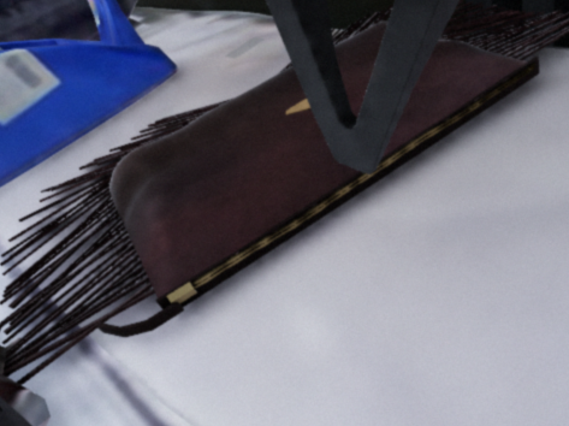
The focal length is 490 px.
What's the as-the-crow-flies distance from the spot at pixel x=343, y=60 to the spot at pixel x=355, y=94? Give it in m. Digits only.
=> 0.046
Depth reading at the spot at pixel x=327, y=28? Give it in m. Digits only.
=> 0.136
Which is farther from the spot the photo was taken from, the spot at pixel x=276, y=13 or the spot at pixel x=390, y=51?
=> spot at pixel x=276, y=13
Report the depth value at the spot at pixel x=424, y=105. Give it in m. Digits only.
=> 0.293
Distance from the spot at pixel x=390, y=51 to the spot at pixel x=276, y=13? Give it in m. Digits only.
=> 0.037
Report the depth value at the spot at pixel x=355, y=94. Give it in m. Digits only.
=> 0.318
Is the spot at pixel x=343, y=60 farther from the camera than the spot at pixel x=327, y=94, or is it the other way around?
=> spot at pixel x=343, y=60
